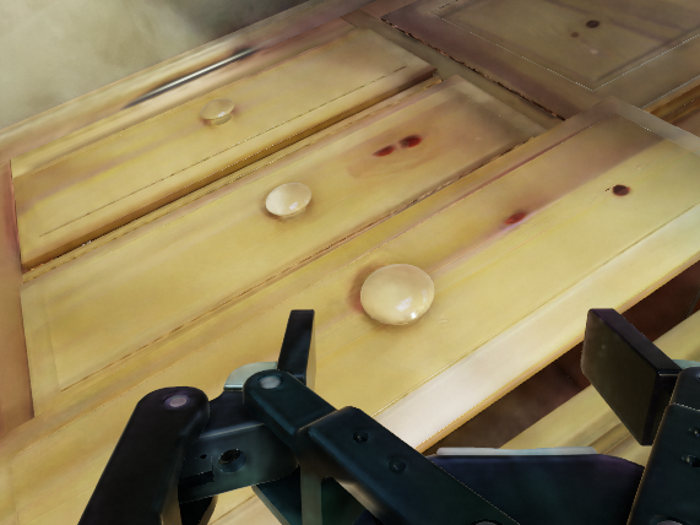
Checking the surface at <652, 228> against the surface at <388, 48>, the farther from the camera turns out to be the surface at <388, 48>.
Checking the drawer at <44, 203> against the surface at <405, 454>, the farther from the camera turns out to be the drawer at <44, 203>.
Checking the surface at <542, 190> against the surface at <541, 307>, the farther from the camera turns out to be the surface at <542, 190>.
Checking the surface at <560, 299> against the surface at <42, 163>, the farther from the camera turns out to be the surface at <42, 163>.
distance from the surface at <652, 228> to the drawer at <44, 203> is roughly 62.3 cm
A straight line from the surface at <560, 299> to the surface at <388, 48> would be 52.1 cm long.
